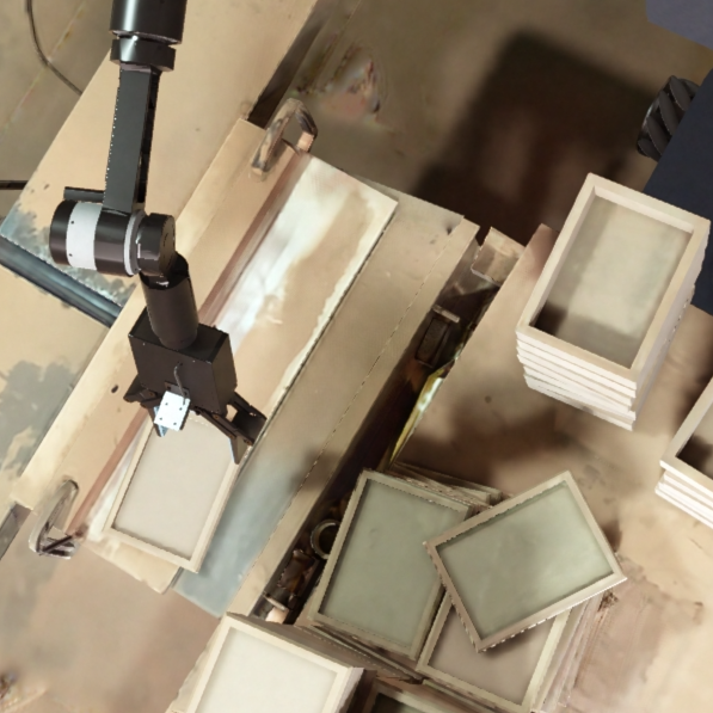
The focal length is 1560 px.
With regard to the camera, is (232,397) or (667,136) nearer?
(232,397)

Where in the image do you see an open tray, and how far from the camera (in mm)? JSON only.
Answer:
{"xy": [639, 258], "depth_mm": 1575}

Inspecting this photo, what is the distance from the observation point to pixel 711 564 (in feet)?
5.716

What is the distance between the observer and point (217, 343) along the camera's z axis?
4.996 feet

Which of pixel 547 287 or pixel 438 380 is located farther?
pixel 438 380

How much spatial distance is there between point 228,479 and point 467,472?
285mm

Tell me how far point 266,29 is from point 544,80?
2.725ft

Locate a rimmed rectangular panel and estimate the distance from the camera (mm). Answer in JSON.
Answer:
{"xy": [366, 594], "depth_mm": 1710}

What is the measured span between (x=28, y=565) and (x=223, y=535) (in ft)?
3.149

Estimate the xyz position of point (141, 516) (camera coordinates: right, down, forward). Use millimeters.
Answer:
(-259, 193, 1877)

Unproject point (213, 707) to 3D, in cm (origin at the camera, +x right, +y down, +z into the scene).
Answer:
(-13.1, 32.0, 142.2)

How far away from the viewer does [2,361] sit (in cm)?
198.8

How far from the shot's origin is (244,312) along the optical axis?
1911mm

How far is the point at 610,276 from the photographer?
1577mm

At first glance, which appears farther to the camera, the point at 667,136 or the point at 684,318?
the point at 667,136

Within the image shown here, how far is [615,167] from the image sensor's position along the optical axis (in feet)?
8.706

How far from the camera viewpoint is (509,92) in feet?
8.914

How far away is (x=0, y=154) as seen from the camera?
2.891m

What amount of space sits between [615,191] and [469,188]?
114.6cm
